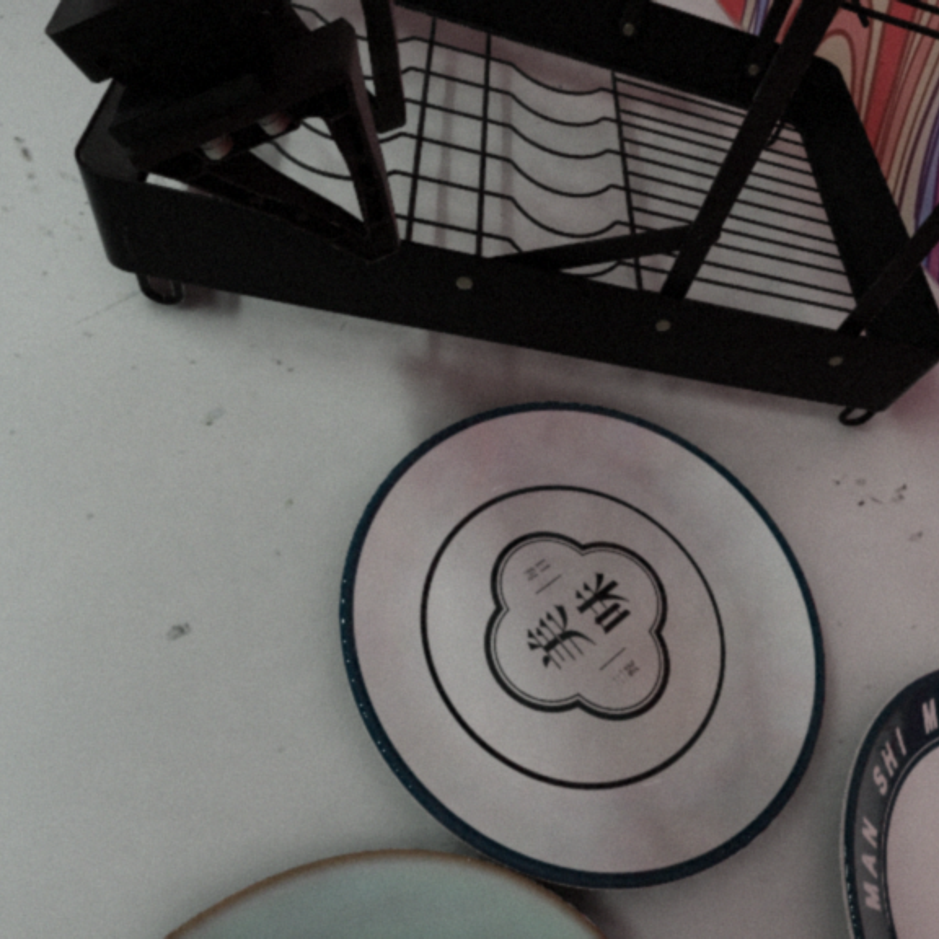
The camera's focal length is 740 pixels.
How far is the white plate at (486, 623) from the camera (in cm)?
27.9
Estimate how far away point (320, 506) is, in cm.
30.9
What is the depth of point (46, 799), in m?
0.230
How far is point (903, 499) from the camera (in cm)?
41.3
